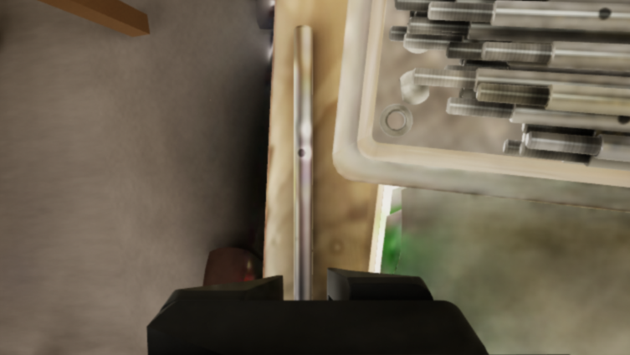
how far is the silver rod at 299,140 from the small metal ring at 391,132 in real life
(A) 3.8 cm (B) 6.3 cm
(A) 3.8 cm
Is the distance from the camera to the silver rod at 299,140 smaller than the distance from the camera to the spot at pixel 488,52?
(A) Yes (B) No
(B) No
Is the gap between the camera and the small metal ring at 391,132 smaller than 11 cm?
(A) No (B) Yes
(A) No
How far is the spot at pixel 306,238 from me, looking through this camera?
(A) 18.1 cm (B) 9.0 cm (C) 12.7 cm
(A) 18.1 cm
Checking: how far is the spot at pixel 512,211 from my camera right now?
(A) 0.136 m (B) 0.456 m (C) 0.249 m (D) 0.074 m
(A) 0.136 m
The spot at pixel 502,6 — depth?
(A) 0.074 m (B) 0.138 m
(B) 0.138 m
